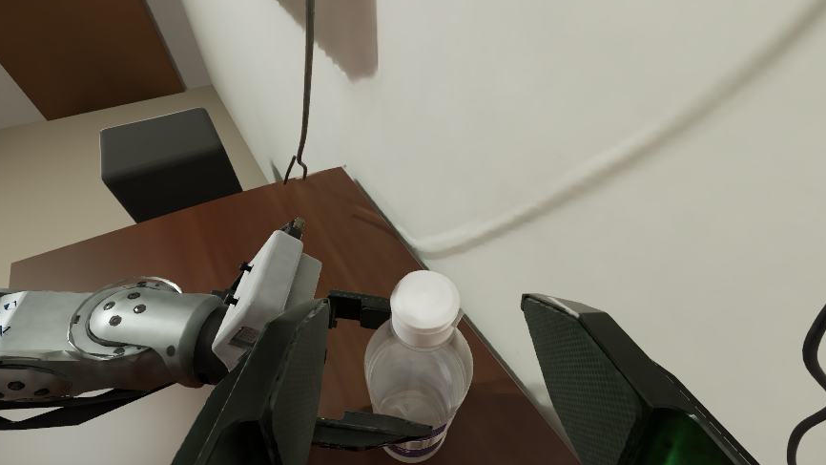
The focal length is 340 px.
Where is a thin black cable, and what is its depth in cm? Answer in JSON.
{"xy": [812, 357], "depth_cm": 10.9}
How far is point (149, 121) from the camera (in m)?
1.095
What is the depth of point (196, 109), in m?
1.147
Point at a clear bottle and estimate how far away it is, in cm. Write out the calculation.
Location: (394, 385)
Edges: (366, 380), (462, 401)
Size in the image = sqrt((462 - 366)**2 + (401 - 380)**2) = 98 px
Real size ~ 5.6 cm
Depth = focal length * real size / size in the image = 340 * 5.6 / 98 = 19.4 cm
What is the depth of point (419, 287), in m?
0.156
